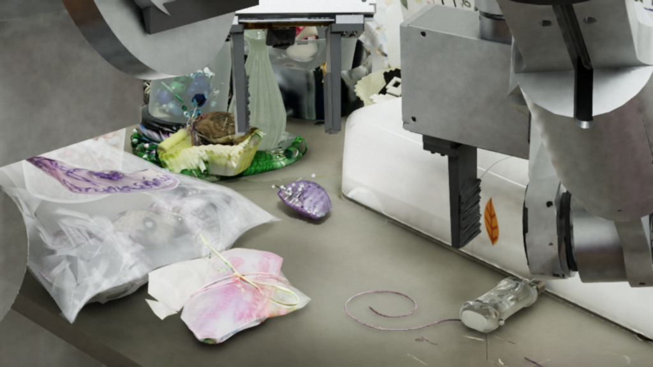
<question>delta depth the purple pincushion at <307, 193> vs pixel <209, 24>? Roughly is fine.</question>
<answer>I'd say 0.7m.</answer>
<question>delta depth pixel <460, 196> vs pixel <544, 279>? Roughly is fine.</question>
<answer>I'd say 0.3m.</answer>
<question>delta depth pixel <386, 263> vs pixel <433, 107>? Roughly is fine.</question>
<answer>I'd say 0.2m.</answer>
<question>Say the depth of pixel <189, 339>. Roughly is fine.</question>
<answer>It's 1.3m away.</answer>
